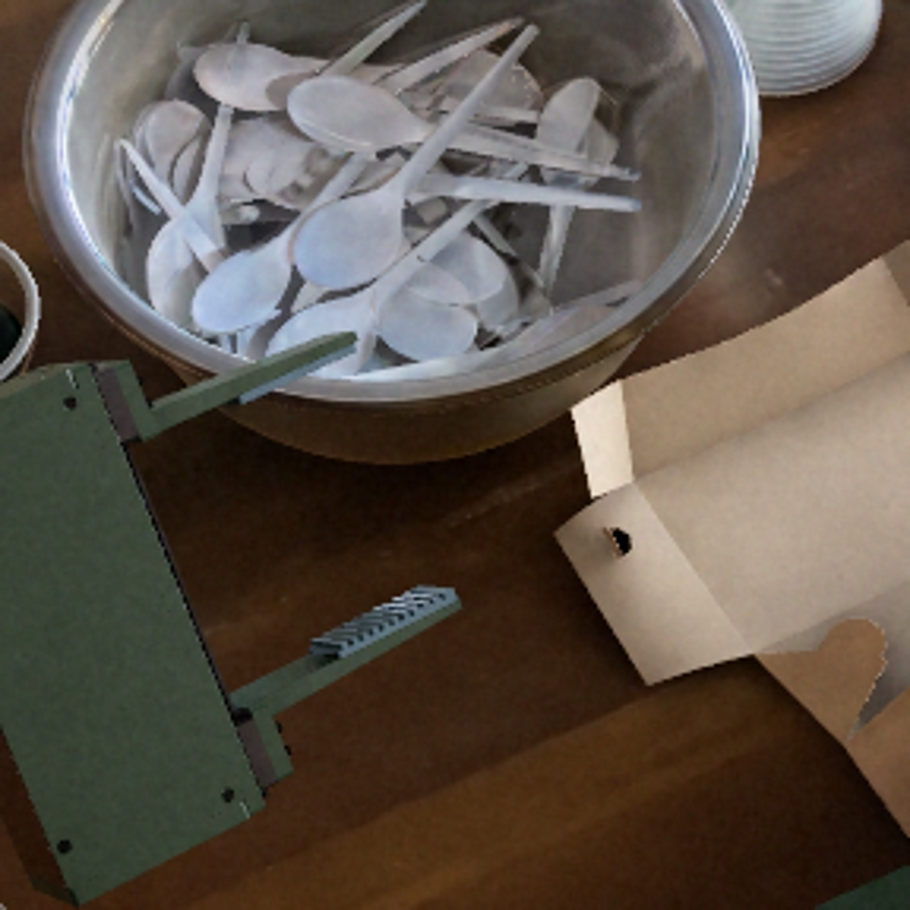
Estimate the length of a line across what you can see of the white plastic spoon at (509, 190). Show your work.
Actual span ≈ 9.7 cm
Edges: (417, 183), (641, 201)
Apparent span = sqrt((641 - 417)^2 + (201 - 183)^2) = 225 px
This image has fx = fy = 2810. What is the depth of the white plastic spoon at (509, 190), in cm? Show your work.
Distance = focal length * actual span / apparent span = 2810 * 9.7 / 225 = 121.1 cm
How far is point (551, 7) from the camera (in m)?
1.261
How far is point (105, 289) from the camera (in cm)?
113.7
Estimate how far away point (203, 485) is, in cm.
122.4
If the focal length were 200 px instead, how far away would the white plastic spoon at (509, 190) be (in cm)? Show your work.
Distance = focal length * actual span / apparent span = 200 * 9.7 / 225 = 8.6 cm
